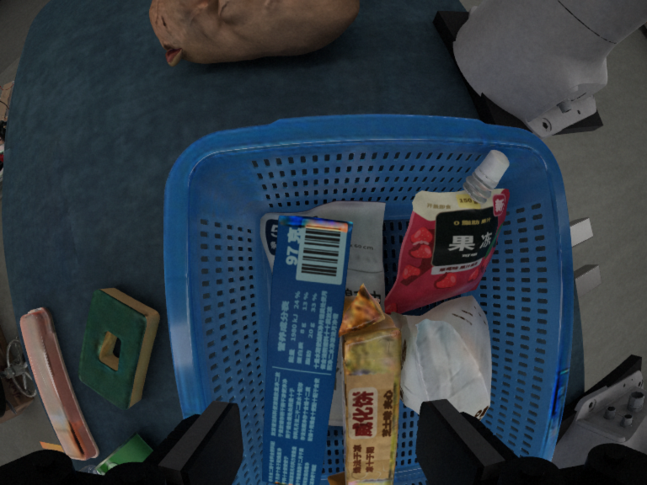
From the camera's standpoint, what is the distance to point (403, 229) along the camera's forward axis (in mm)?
266

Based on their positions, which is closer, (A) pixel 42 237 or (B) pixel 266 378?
(B) pixel 266 378

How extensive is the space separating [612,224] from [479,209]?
5.245 ft

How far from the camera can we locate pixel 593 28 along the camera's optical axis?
12.2cm

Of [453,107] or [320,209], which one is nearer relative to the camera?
[320,209]

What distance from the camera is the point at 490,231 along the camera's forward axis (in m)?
0.200

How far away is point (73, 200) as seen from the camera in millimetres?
266

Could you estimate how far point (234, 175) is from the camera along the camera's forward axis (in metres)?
0.190

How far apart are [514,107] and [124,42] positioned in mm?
476

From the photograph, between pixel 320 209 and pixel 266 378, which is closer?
pixel 266 378

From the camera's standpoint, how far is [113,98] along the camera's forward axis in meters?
0.276

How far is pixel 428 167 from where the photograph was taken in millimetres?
197

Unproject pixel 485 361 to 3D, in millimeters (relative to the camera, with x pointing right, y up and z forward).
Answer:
(106, -78, 170)

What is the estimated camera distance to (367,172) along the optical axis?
20.3 centimetres

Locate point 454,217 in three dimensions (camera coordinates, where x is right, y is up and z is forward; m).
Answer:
(0.089, 0.017, 0.194)

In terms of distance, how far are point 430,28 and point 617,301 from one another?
1.649m

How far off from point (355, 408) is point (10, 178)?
518 millimetres
